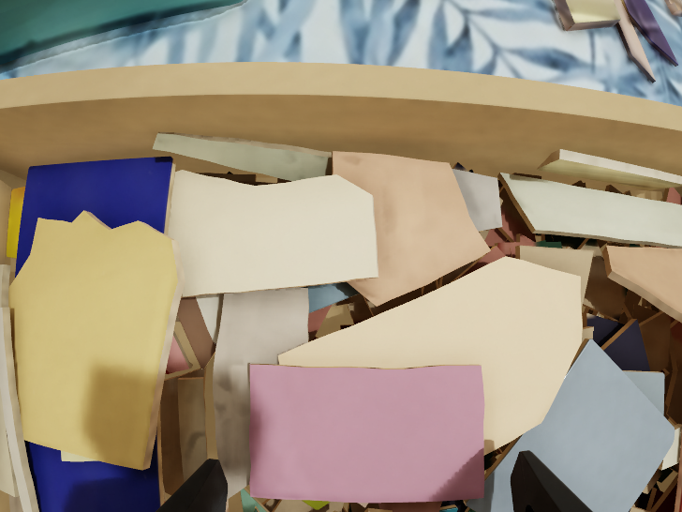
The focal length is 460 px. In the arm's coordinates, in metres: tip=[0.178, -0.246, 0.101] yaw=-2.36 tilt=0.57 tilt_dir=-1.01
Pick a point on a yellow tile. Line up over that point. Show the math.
Yellow tile: at (80, 285)
Going straight down, the gripper lands at: (363, 462)
Error right in the picture ≈ -0.088 m
Error up in the picture ≈ 0.051 m
Picture right, in the arm's axes = (cos(yaw), sin(yaw)) = (cos(-2.36), sin(-2.36)) = (-0.710, -0.704)
Picture up, in the arm's axes = (-sin(yaw), cos(yaw)) = (0.704, -0.710)
Move = error right × picture right + error up × picture up = -0.088 × (-0.710, -0.704) + 0.051 × (0.704, -0.710) = (0.098, 0.026) m
New position = tip + move = (0.178, -0.246) + (0.098, 0.026) = (0.276, -0.220) m
Length of the move = √(0.098² + 0.026²) = 0.101 m
Lined up already (within 0.02 m)? 0.101 ≥ 0.02, so no
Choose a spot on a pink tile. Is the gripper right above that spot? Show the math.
Pink tile: at (410, 449)
Going straight down, the gripper lands at: (363, 462)
Error right in the picture ≈ 0.014 m
Error up in the picture ≈ 0.004 m
Picture right, in the arm's axes = (cos(yaw), sin(yaw)) = (cos(-2.36), sin(-2.36)) = (-0.710, -0.704)
Picture up, in the arm's axes = (-sin(yaw), cos(yaw)) = (0.704, -0.710)
Move = error right × picture right + error up × picture up = 0.014 × (-0.710, -0.704) + 0.004 × (0.704, -0.710) = (-0.007, -0.013) m
New position = tip + move = (0.178, -0.246) + (-0.007, -0.013) = (0.171, -0.259) m
Length of the move = √((-0.007)² + (-0.013)²) = 0.015 m
Lined up (within 0.02 m)? 0.015 < 0.02, so yes
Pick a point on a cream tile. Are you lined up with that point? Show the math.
Cream tile: at (532, 316)
Going straight down, the gripper lands at: (363, 462)
Error right in the picture ≈ 0.052 m
Error up in the picture ≈ 0.043 m
Picture right, in the arm's axes = (cos(yaw), sin(yaw)) = (cos(-2.36), sin(-2.36)) = (-0.710, -0.704)
Picture up, in the arm's axes = (-sin(yaw), cos(yaw)) = (0.704, -0.710)
Move = error right × picture right + error up × picture up = 0.052 × (-0.710, -0.704) + 0.043 × (0.704, -0.710) = (-0.007, -0.067) m
New position = tip + move = (0.178, -0.246) + (-0.007, -0.067) = (0.171, -0.313) m
Length of the move = √((-0.007)² + (-0.067)²) = 0.067 m
Lined up (within 0.02 m)? 0.067 ≥ 0.02, so no
